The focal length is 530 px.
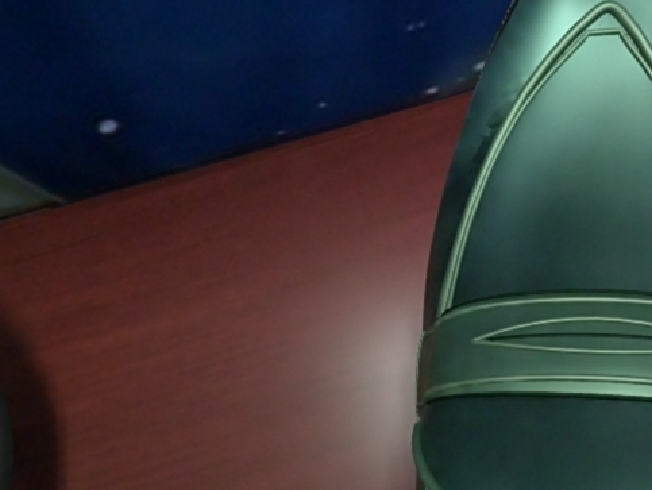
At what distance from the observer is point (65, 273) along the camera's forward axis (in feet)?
1.228

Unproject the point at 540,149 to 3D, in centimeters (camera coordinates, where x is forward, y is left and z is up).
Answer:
(15.0, -6.4, 2.8)

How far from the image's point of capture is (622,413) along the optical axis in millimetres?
97

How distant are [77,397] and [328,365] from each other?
0.151 m

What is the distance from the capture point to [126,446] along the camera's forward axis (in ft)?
1.065

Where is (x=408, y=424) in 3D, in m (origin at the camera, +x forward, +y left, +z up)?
(0.292, -0.049, -0.105)

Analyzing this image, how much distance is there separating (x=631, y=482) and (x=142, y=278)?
0.323 metres

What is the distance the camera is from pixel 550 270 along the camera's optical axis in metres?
0.128

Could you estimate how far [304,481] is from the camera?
294 mm

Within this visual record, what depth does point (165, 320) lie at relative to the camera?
0.348 meters

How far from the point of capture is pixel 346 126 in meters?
0.372

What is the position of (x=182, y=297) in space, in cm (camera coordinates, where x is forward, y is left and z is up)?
(35.1, 8.4, -3.6)

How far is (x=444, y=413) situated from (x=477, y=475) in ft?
0.062

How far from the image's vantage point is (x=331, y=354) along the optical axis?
317 millimetres

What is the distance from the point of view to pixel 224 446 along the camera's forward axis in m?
0.312
